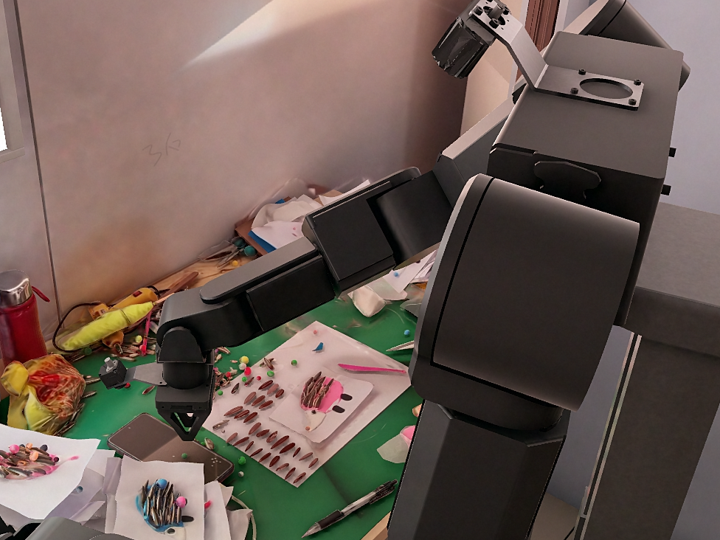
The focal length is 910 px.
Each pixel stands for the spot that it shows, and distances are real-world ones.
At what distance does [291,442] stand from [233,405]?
0.11 metres

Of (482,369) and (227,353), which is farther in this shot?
(227,353)

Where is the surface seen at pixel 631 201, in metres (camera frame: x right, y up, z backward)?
(0.174, 0.044, -0.578)

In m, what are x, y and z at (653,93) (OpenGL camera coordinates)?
(0.224, 0.134, -0.685)

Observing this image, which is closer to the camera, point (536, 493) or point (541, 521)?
point (536, 493)

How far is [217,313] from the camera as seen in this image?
1.08 metres

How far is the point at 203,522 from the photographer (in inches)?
42.94

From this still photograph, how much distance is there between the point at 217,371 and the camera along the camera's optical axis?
4.567ft

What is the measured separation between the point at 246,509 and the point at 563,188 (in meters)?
0.73

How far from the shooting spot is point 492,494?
57.2 centimetres

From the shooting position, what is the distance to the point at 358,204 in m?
1.12

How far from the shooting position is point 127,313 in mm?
1406

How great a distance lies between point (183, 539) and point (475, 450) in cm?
60.3

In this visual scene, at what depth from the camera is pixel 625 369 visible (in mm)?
831

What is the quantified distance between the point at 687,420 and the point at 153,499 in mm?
633

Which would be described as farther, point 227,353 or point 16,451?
point 227,353

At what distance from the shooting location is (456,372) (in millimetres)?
550
